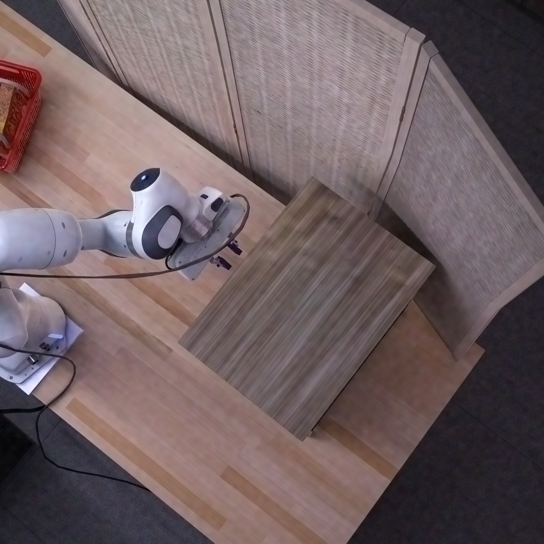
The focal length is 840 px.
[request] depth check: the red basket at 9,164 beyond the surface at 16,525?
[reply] No.
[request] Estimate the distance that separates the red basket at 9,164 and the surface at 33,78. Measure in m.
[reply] Approx. 0.23 metres.
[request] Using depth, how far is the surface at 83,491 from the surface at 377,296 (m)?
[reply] Approx. 1.60 metres.
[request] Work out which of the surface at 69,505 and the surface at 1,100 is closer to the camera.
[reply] The surface at 1,100.
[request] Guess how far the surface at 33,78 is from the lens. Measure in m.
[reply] Approx. 2.14 metres.
